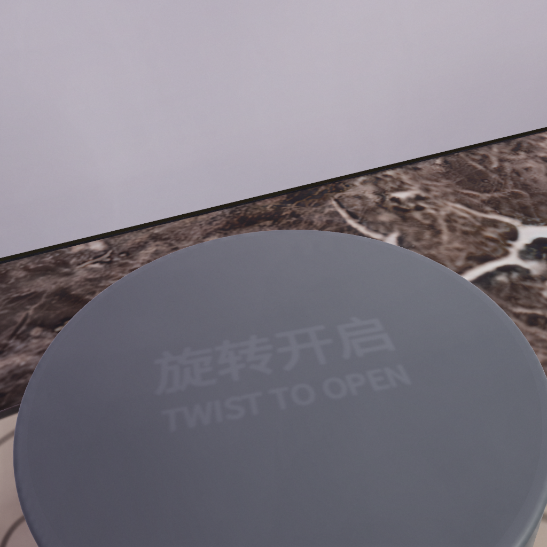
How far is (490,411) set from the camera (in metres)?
0.050

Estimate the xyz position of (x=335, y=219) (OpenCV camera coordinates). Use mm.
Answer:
(32, -28, 288)

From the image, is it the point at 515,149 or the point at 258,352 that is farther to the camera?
the point at 515,149

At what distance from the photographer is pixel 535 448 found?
0.153 ft

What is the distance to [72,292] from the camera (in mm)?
256

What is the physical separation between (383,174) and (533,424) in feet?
0.932

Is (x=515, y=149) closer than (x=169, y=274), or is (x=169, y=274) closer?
(x=169, y=274)

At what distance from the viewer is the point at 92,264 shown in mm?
272

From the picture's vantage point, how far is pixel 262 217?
29.5cm

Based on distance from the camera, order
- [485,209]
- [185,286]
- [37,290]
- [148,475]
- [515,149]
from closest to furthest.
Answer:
[148,475] → [185,286] → [37,290] → [485,209] → [515,149]

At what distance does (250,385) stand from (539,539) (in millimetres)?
129

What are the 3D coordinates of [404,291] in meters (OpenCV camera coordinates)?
(0.015, 0.002, 0.064)

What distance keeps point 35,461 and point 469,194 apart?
0.935ft

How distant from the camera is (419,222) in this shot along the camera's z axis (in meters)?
0.281

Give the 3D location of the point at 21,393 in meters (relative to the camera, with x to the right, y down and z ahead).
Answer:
(-0.095, 0.045, 0.211)

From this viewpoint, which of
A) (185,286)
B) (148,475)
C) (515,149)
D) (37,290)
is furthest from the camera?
(515,149)

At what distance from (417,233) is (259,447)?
0.240 metres

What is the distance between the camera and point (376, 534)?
4.2 cm

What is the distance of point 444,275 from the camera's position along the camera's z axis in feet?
0.215

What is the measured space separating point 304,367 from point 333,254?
0.064 feet

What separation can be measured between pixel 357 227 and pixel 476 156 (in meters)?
0.102

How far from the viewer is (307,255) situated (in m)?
0.070

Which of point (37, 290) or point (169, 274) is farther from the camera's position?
point (37, 290)
